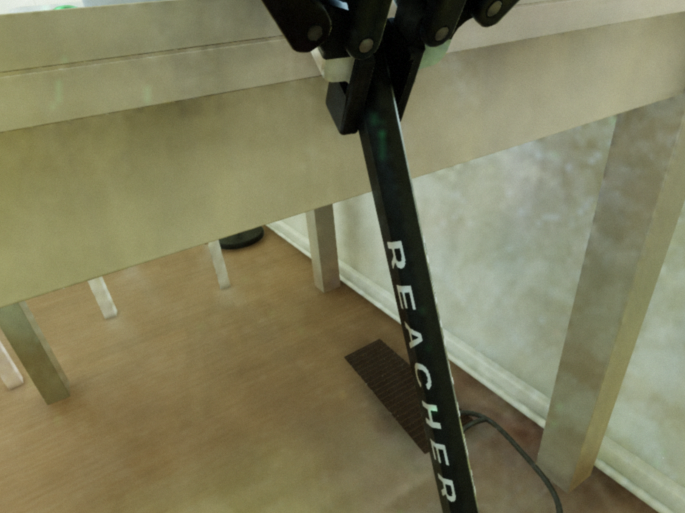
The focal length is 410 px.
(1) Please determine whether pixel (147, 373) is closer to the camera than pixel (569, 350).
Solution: no
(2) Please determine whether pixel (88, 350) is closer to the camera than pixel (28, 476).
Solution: no
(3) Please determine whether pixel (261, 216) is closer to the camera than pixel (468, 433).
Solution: yes
